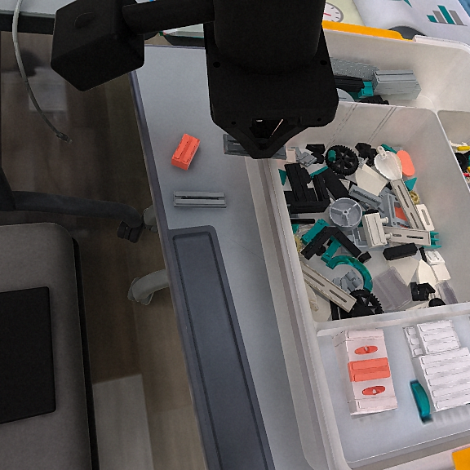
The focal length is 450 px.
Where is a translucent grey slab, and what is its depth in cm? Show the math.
Position in the image: (399, 294)
Opposite edges: (380, 273), (402, 306)
Size in the image = √((402 - 380)² + (306 - 273)²) = 40 px
Real size ≈ 3.6 cm
Distance = focal length · real size / size in the image = 450 · 3.6 / 40 = 40.5 cm
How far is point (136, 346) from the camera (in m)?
0.927
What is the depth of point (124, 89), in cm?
121.3
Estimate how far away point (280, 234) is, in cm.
33.3
